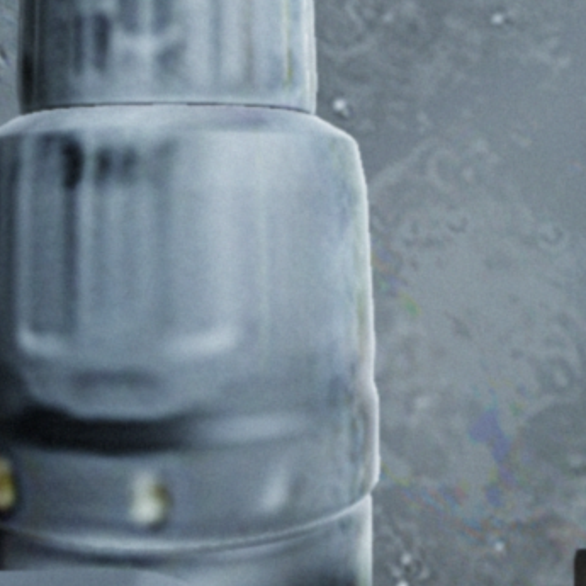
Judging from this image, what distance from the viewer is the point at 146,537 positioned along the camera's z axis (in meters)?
0.098

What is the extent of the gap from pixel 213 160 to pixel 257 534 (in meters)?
0.038

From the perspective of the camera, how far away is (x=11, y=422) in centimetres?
10.1

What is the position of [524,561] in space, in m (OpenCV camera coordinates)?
(0.074, 0.086, 0.327)

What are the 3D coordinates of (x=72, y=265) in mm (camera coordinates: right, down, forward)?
(-22, -3, 97)

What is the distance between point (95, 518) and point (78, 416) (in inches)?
0.40

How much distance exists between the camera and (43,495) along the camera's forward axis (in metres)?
0.100

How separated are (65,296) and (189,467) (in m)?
0.021

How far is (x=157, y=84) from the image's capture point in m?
0.101

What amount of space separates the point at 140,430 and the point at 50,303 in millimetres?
16

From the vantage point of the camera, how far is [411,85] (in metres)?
0.310

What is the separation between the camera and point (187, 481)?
0.098m

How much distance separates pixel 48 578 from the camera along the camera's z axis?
0.161 ft

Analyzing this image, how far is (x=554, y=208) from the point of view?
0.317 meters

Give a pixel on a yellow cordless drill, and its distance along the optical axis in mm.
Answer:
[206, 321], 97 mm
